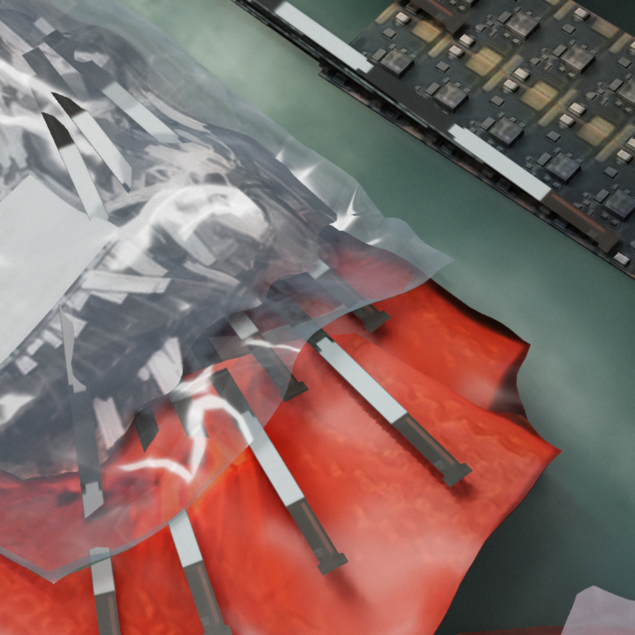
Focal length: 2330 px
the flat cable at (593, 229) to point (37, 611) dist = 21cm
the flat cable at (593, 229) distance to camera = 70cm
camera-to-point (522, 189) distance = 71cm
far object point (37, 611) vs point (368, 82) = point (368, 82)
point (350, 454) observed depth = 65cm
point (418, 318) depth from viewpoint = 67cm
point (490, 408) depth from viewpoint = 66cm
